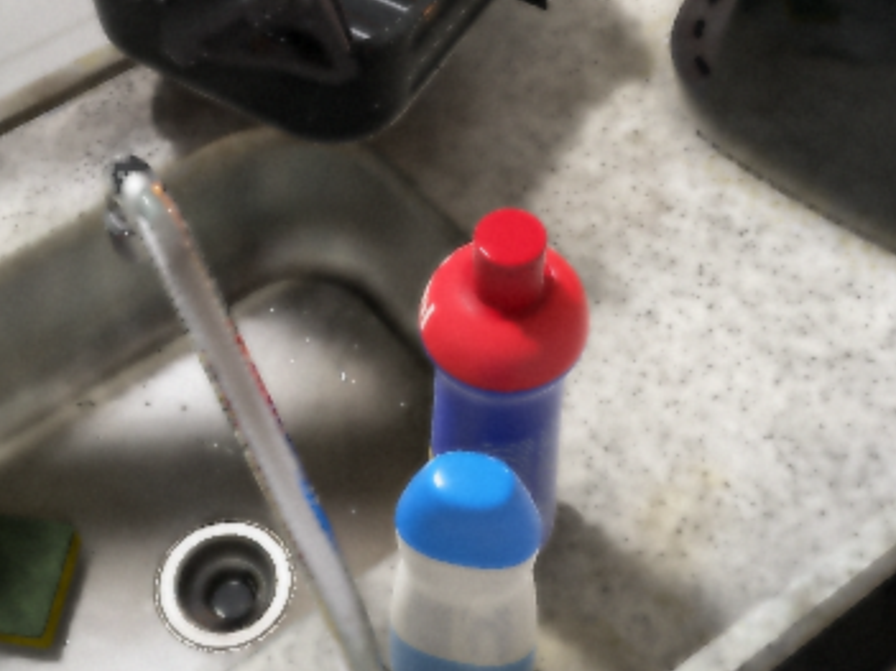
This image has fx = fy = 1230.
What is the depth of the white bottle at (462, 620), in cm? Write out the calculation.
Physical size: about 6.1 cm
Endpoints: (390, 615), (535, 625)
Size in pixels = sqrt((535 - 390)^2 + (625 - 615)^2) = 145 px
Depth = focal length * physical size / size in pixels = 1230 * 6.1 / 145 = 51.7 cm
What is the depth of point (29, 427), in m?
0.832
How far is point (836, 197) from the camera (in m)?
0.698
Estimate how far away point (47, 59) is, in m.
1.985
